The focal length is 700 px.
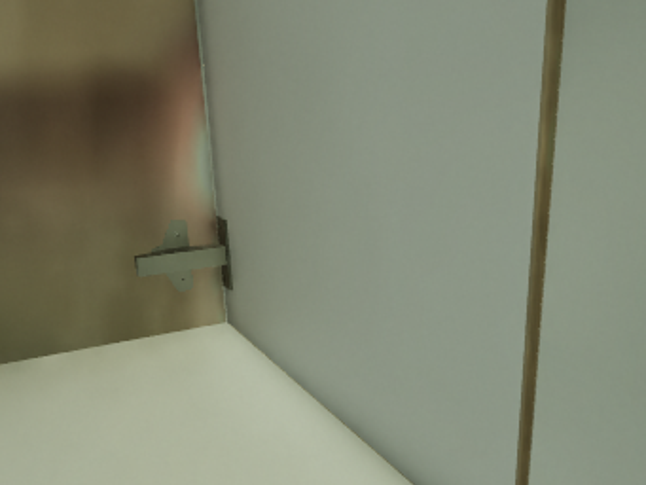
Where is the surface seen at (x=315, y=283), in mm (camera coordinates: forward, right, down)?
(440, -6, 28)

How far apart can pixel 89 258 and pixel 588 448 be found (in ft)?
1.42

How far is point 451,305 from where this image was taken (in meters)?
0.31

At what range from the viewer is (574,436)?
0.25m

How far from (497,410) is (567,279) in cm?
6.9

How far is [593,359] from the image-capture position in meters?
0.24

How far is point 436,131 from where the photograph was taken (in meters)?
0.31

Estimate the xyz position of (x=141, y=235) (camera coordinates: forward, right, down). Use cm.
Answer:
(58.3, -15.2, -0.3)

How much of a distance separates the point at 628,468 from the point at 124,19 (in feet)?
1.55

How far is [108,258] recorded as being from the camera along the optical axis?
57.4 centimetres

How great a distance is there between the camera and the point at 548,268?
25.6 centimetres

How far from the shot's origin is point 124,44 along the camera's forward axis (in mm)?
555

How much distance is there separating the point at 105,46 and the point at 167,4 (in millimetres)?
58

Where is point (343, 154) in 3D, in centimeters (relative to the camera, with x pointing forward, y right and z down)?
(38.4, 1.0, -4.3)

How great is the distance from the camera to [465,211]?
0.29 meters

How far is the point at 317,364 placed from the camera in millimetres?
455
